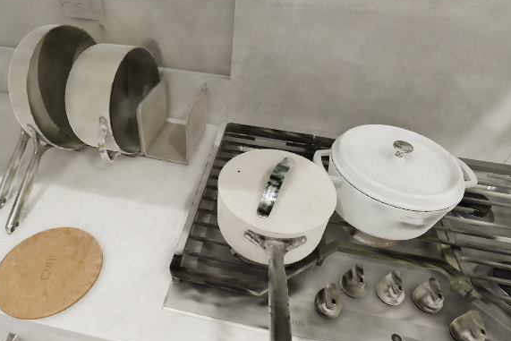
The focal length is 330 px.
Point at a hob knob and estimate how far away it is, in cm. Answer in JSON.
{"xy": [472, 331], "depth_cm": 51.2}
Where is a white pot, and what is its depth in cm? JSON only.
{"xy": [389, 217], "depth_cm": 57.4}
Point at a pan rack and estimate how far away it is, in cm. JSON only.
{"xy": [166, 140], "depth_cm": 91.8}
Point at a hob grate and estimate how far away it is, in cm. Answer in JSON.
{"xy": [225, 279], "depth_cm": 55.5}
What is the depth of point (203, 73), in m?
0.917
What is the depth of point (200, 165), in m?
0.852
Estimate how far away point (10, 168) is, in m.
0.736
